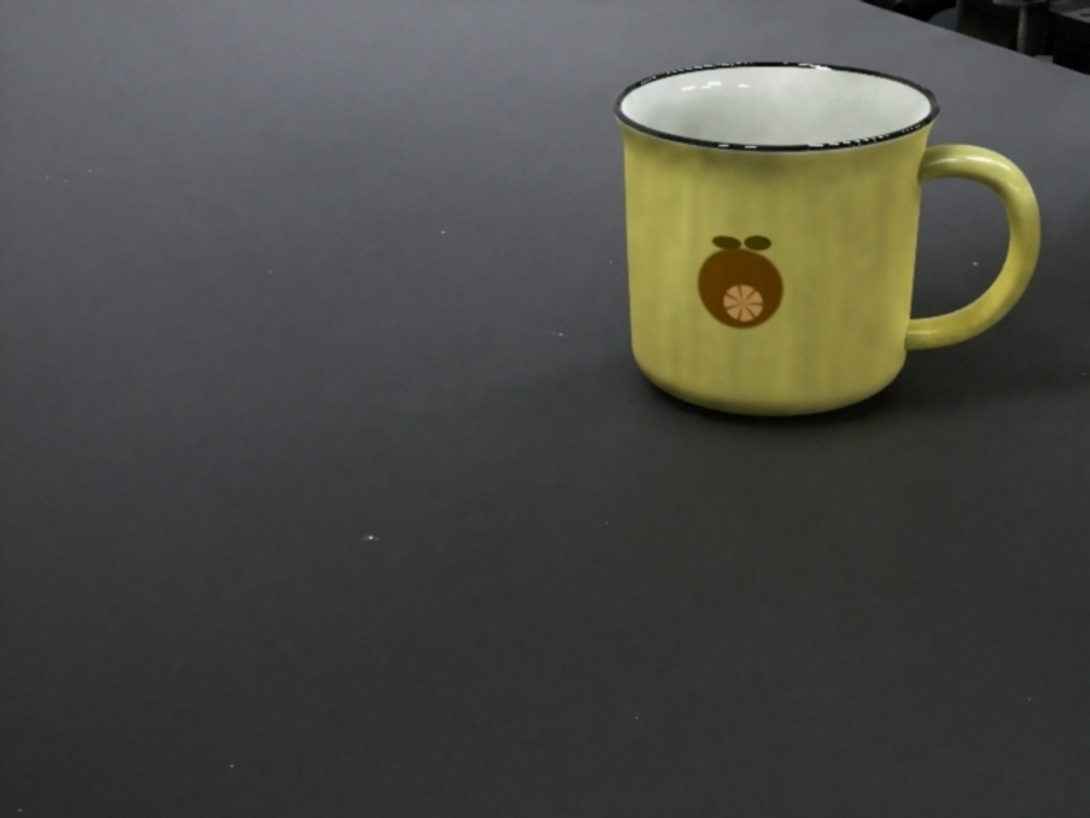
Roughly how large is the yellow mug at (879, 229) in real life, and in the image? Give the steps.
Physical size ~ 11.9 cm
Edge pixels: (627, 249), (1040, 217)
Size in pixels = sqrt((1040 - 627)**2 + (249 - 217)**2) = 414 px
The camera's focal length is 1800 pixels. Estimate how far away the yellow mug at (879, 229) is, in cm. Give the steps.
Distance = focal length * physical size / size in pixels = 1800 * 11.9 / 414 = 51.7 cm
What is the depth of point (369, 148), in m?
0.808
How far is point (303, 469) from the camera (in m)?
0.515
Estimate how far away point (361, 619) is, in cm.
43.9
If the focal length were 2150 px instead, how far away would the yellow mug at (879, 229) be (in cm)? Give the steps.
Distance = focal length * physical size / size in pixels = 2150 * 11.9 / 414 = 61.8 cm
